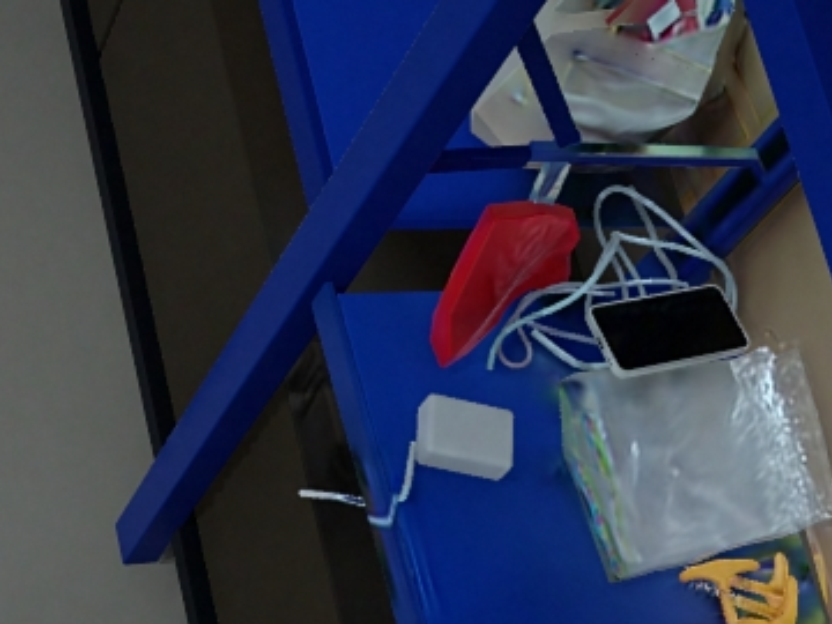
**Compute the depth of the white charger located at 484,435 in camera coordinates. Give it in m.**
1.80 m

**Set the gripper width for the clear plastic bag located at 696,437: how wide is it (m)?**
0.25 m

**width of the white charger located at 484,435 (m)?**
0.09 m

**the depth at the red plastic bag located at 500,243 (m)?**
1.82 m

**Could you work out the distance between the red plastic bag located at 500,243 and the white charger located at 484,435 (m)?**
0.18 m

